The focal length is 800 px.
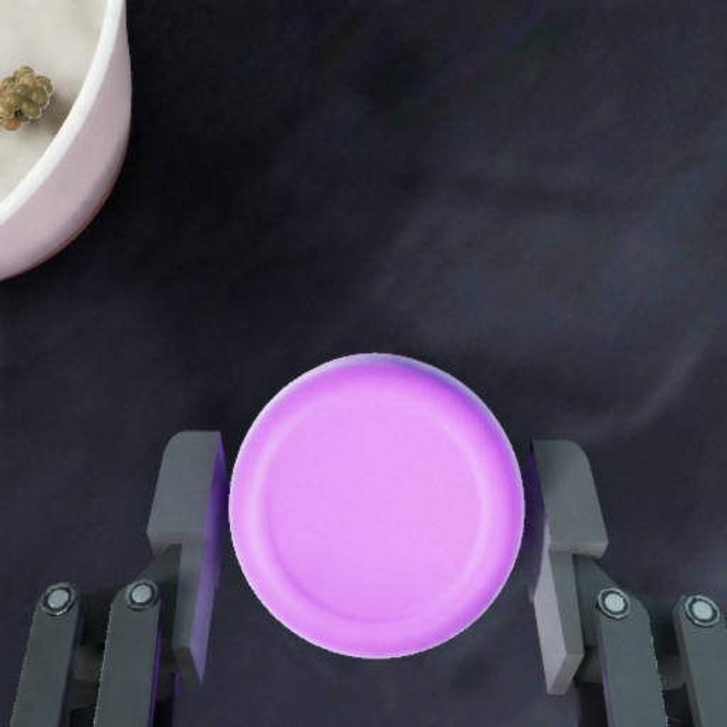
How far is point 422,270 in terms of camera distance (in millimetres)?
214

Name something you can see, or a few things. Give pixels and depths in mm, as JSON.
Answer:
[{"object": "purple cup", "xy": [395, 460], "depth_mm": 115}]

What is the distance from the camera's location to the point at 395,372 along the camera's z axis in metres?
0.117

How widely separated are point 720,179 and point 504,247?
6.2 centimetres

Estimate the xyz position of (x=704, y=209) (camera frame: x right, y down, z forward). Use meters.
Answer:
(0.092, -0.042, 0.216)

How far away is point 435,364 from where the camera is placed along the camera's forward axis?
0.212 m

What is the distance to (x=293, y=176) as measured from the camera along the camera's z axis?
0.217 metres

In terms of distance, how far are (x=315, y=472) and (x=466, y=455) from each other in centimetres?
2.2

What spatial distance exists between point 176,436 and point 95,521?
9.3 centimetres

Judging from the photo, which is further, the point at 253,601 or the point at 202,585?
the point at 253,601

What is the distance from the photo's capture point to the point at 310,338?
213 mm

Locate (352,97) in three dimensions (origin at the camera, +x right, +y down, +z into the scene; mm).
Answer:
(-3, -73, 218)

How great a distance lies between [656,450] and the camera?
0.211 meters

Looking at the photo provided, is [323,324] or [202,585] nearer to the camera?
[202,585]

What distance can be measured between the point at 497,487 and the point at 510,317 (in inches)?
4.17

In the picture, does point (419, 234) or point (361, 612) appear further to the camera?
point (419, 234)

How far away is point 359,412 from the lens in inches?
4.57

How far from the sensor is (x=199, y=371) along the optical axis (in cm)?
21.2
